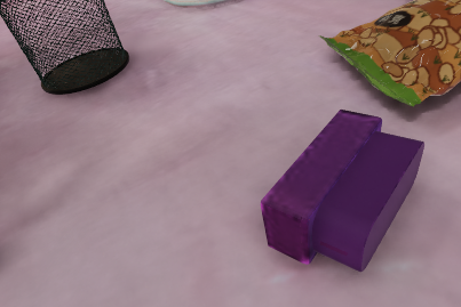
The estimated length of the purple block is 7 centimetres.
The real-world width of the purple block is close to 4 centimetres.
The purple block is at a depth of 13 centimetres.
